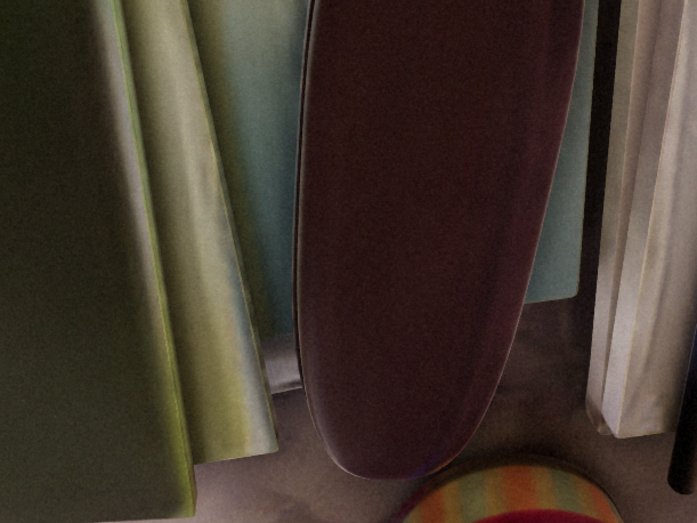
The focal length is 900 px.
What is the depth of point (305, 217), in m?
0.20
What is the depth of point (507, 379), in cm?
27.2
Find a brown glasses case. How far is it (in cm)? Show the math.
Location: (462, 118)
Edge pixels: (298, 113), (561, 144)
Apparent span = sqrt((561 - 298)^2 + (144 - 113)^2) = 265 px
Real span ≈ 5.6 cm
Depth = focal length * real span / apparent span = 900 * 5.6 / 265 = 19.0 cm
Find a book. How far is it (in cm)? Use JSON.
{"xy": [162, 43], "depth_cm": 19.6}
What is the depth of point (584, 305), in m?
0.26
